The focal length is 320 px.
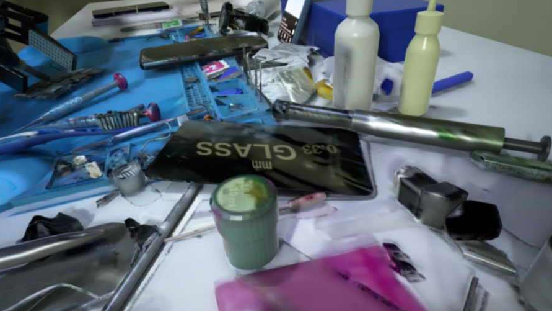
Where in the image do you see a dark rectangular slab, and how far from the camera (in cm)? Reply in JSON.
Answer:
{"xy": [120, 12], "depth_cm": 70.9}

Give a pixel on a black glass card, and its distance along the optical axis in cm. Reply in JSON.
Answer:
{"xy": [342, 151], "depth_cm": 23.0}

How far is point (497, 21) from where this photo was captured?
0.464m

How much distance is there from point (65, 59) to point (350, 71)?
36.5 centimetres

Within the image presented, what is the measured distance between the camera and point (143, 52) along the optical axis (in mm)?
421

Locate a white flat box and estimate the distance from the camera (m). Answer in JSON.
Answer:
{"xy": [170, 11], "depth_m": 0.725}

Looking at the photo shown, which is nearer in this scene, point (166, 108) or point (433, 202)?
point (433, 202)

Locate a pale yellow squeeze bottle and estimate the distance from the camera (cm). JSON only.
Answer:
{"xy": [420, 49], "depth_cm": 24.3}

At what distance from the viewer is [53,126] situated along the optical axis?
0.949 feet

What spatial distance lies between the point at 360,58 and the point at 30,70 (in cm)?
33.1

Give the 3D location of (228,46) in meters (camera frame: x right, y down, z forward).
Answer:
(-0.062, -0.142, 0.414)

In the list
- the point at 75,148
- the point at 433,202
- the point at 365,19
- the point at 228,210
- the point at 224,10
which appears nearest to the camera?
the point at 228,210

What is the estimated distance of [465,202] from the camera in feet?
0.516

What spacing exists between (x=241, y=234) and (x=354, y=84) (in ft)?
0.530

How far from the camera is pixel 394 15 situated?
354 millimetres

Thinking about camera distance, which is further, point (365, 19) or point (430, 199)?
point (365, 19)

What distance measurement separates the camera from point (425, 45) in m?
0.241

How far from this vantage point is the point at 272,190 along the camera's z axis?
5.84 inches

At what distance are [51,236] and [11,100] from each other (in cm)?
27.8

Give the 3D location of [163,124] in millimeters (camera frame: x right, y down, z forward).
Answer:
(-98, -27, 279)

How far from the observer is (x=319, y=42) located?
0.426 m
